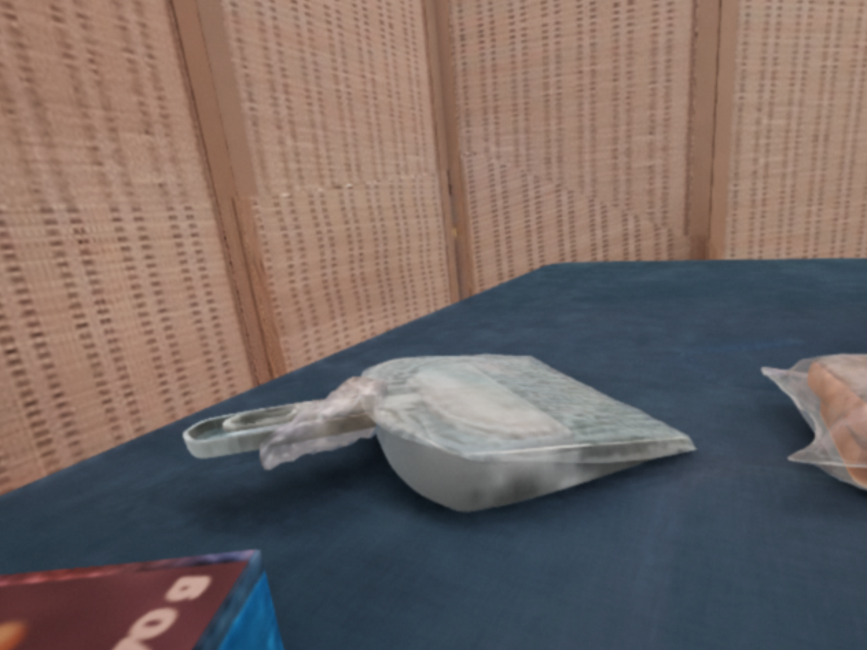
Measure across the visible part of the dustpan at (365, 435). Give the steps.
Physical span ≈ 20.4 cm
Edge pixels: (184, 440), (673, 427)
Span in pixels = √((673 - 184)² + (440 - 427)²) = 489 px
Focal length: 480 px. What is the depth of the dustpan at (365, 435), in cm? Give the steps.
Depth = focal length · physical span / span in pixels = 480 · 20.4 / 489 = 20.0 cm
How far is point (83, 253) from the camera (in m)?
0.506
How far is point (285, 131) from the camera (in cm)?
71.9
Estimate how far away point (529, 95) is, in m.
0.950
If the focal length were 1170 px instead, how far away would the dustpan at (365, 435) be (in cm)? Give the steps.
Depth = focal length · physical span / span in pixels = 1170 · 20.4 / 489 = 48.8 cm
